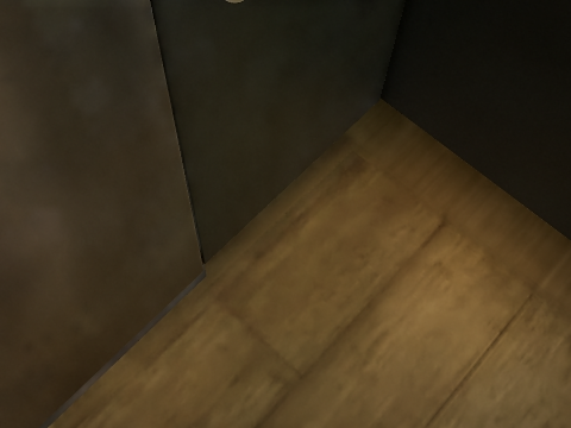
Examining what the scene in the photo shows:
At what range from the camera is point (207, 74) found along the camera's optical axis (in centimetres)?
47.1

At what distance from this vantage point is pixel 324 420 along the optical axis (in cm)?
76.5

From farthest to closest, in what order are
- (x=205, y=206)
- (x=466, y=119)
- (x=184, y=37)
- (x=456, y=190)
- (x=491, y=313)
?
(x=456, y=190) → (x=491, y=313) → (x=466, y=119) → (x=205, y=206) → (x=184, y=37)

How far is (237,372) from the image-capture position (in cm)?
78.6

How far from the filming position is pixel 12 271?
428mm

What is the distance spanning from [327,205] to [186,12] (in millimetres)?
500

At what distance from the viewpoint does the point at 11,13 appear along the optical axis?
0.971 feet

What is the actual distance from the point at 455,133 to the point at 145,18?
0.47 meters

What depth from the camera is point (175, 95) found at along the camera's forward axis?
0.46 metres

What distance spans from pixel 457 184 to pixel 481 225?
6.3 cm

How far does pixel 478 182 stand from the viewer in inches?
35.52

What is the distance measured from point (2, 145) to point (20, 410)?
0.31 meters

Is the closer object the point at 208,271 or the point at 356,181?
the point at 208,271

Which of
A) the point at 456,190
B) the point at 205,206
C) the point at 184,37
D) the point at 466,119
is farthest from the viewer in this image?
the point at 456,190

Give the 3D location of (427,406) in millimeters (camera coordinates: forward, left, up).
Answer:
(775, -159, -215)

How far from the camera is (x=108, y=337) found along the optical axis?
62.0 cm

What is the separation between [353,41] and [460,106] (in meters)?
0.16

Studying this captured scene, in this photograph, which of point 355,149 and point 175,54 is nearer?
point 175,54

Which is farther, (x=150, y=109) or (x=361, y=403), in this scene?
(x=361, y=403)

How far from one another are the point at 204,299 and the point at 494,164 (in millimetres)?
364

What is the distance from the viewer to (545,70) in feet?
1.98

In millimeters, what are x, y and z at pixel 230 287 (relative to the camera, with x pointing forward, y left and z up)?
(830, 66, -87)

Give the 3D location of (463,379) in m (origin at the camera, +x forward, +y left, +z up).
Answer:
(0.789, -0.203, -0.189)
